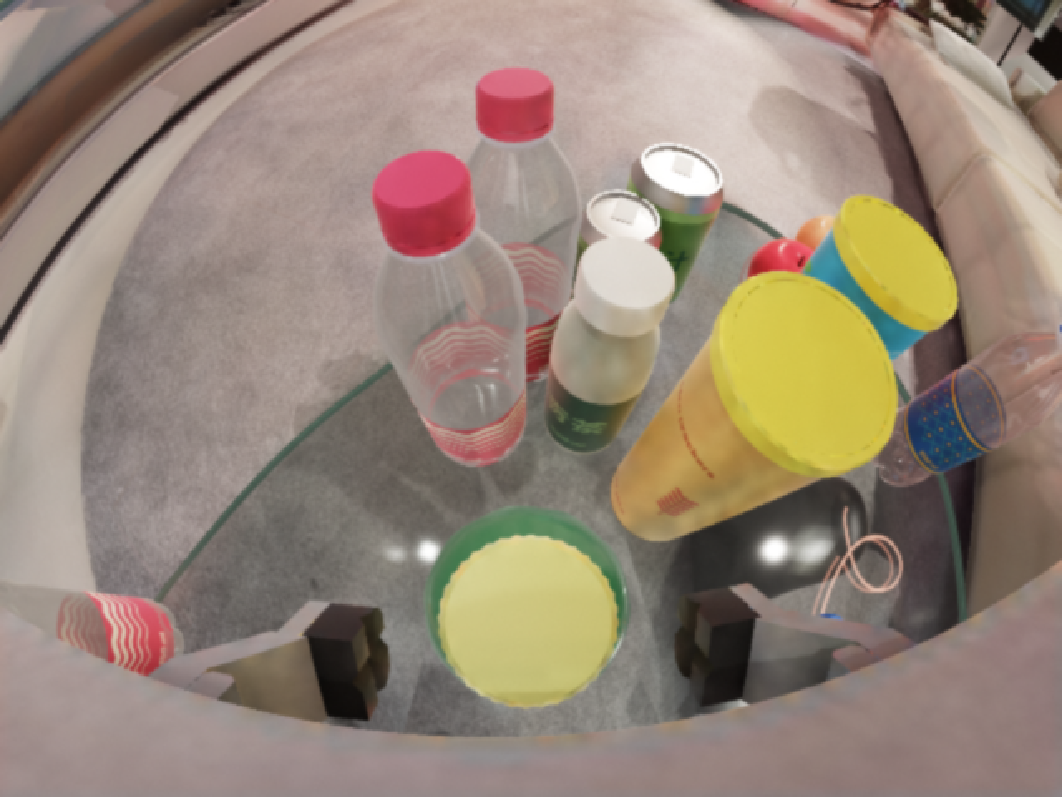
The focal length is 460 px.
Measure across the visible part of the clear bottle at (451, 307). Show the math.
Real size ≈ 5.8 cm
Edges: (373, 309), (525, 307)
Size in the image = √((525 − 373)² + (309 − 307)²) = 152 px
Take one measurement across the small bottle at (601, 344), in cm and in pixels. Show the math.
Real size ≈ 5.0 cm
Edges: (556, 329), (655, 362)
Size in the image = √((655 − 556)² + (362 − 329)²) = 104 px
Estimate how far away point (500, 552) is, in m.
0.073
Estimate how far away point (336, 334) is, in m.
0.799
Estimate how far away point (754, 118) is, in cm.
113.0
